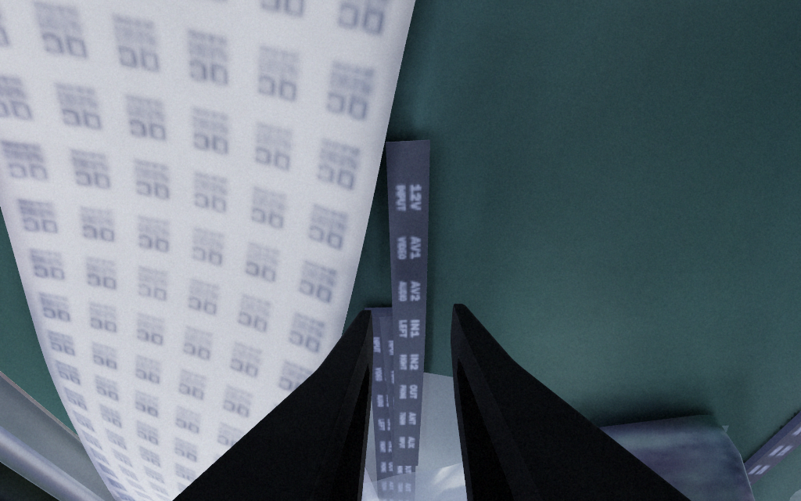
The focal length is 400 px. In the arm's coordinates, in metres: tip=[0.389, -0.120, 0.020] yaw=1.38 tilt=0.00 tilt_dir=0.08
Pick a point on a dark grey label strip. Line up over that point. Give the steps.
Dark grey label strip: at (404, 254)
Going straight down, the gripper lands at: (410, 277)
Error right in the image: about -0.003 m
Error up in the image: about 0.010 m
Image right, in the arm's axes = (cos(yaw), sin(yaw)) = (cos(1.38), sin(1.38)) = (0.190, 0.982)
Image up, in the arm's axes = (-sin(yaw), cos(yaw)) = (-0.982, 0.190)
Move = error right * image right + error up * image up = -0.003 * (0.190, 0.982) + 0.010 * (-0.982, 0.190) = (-0.010, -0.001) m
New position = tip + move = (0.389, -0.120) + (-0.010, -0.001) = (0.379, -0.121) m
Length of the move = sqrt((-0.010)^2 + (-0.001)^2) = 0.010 m
Lined up before moving (within 0.02 m)? 0.010 < 0.02, so yes
